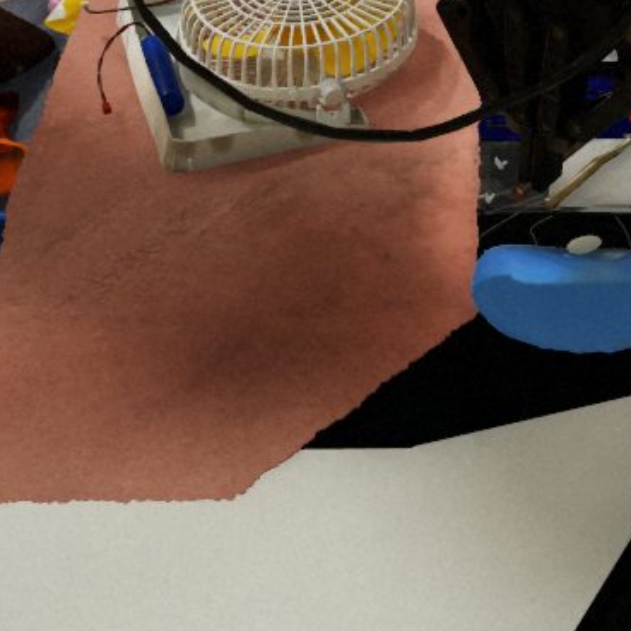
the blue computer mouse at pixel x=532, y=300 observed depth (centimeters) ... 66
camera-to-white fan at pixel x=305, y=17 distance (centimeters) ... 80
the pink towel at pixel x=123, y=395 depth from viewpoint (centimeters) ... 65
